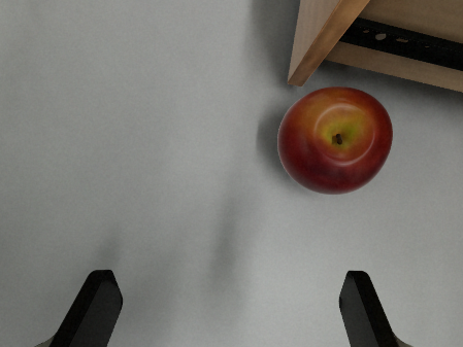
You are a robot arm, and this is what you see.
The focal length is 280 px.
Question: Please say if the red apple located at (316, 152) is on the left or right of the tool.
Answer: Right

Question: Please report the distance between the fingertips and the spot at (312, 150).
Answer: 9.8 centimetres

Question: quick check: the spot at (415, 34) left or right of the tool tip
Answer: Right

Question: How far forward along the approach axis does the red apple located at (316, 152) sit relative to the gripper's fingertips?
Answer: 8.3 centimetres

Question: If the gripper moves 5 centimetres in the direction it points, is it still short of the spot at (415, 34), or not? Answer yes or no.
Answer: Yes

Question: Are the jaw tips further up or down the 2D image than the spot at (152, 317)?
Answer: Up

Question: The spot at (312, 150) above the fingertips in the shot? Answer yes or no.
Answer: Yes

